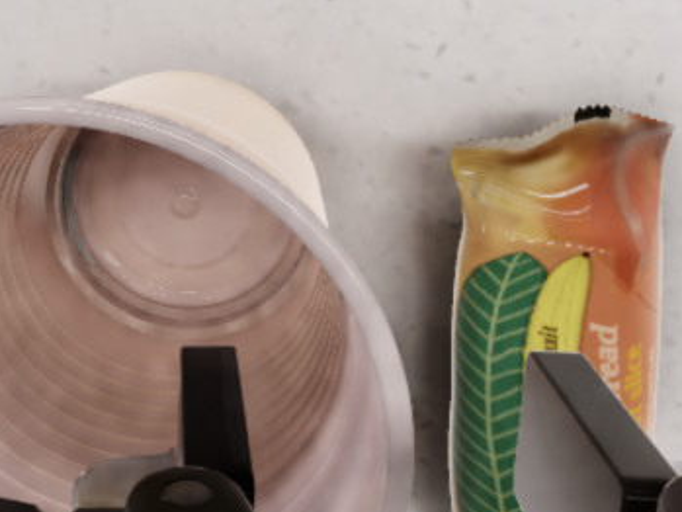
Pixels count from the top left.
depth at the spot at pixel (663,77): 27.2 centimeters
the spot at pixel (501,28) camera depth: 27.0 centimeters
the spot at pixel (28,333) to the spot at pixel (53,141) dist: 4.1 centimeters
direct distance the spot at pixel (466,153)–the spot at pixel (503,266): 2.3 centimeters
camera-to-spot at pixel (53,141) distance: 26.6 centimeters
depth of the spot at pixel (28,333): 25.4 centimeters
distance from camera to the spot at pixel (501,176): 26.1 centimeters
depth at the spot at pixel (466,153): 26.1 centimeters
